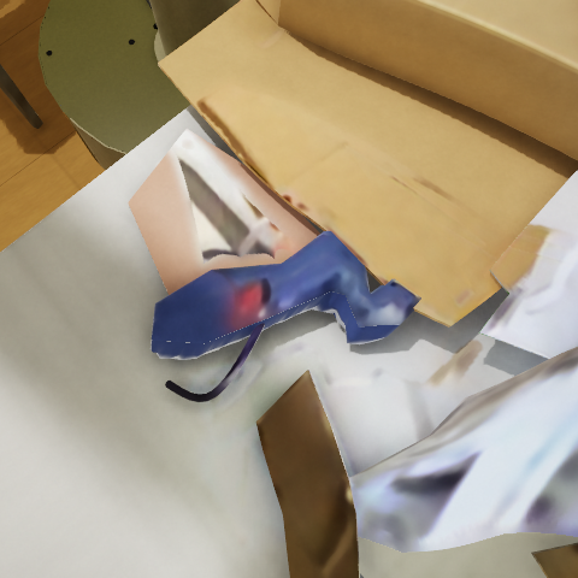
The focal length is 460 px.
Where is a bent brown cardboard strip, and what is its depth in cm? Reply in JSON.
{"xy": [323, 542], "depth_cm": 19.4}
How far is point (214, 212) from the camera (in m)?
0.262
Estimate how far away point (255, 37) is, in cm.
30.2
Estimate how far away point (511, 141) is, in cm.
27.2
